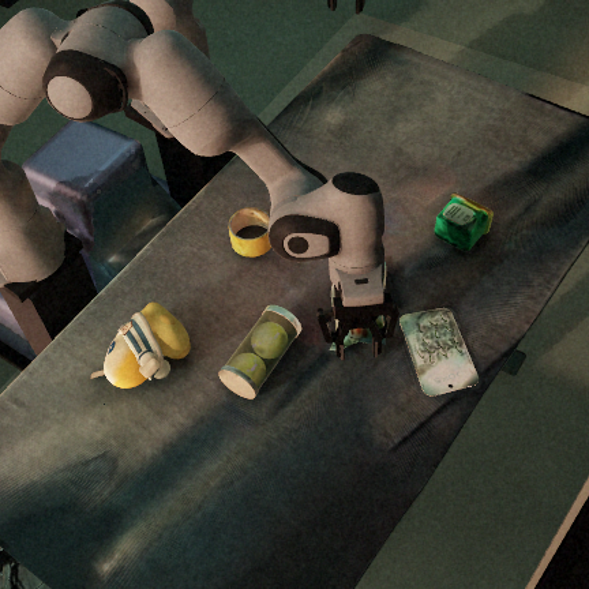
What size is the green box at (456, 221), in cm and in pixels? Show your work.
Real size: about 8.9 cm
Opposite edges: (440, 212), (481, 235)
Size in pixels = sqrt((481 - 440)^2 + (235 - 212)^2) = 47 px
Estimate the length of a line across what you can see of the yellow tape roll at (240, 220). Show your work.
Real size: about 9.9 cm
Opposite edges: (248, 207), (250, 256)
Size in pixels = sqrt((250 - 248)^2 + (256 - 207)^2) = 49 px
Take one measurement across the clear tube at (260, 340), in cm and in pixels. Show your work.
Real size: about 7.0 cm
Opposite edges: (249, 332), (282, 356)
Size in pixels = sqrt((282 - 249)^2 + (356 - 332)^2) = 41 px
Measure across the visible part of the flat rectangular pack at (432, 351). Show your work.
Real size: about 9.7 cm
Opposite edges: (411, 359), (463, 341)
Size in pixels = sqrt((463 - 411)^2 + (359 - 341)^2) = 55 px
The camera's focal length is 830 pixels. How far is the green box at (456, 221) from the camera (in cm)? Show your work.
Depth = focal length * real size / size in pixels = 830 * 8.9 / 47 = 157.2 cm
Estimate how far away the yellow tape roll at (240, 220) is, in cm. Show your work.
Depth = focal length * real size / size in pixels = 830 * 9.9 / 49 = 167.7 cm
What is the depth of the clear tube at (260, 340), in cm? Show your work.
Depth = focal length * real size / size in pixels = 830 * 7.0 / 41 = 141.7 cm
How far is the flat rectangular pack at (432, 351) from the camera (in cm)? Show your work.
Depth = focal length * real size / size in pixels = 830 * 9.7 / 55 = 146.4 cm
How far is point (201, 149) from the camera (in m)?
1.196
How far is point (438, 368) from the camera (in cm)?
143.0
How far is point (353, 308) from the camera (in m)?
1.297
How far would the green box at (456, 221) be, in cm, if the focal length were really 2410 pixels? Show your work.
Depth = focal length * real size / size in pixels = 2410 * 8.9 / 47 = 456.4 cm
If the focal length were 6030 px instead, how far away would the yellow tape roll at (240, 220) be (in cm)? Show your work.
Depth = focal length * real size / size in pixels = 6030 * 9.9 / 49 = 1218.3 cm
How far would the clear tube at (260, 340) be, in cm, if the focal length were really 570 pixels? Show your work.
Depth = focal length * real size / size in pixels = 570 * 7.0 / 41 = 97.3 cm
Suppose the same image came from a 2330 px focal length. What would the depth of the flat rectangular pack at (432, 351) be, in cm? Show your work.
Depth = focal length * real size / size in pixels = 2330 * 9.7 / 55 = 410.9 cm
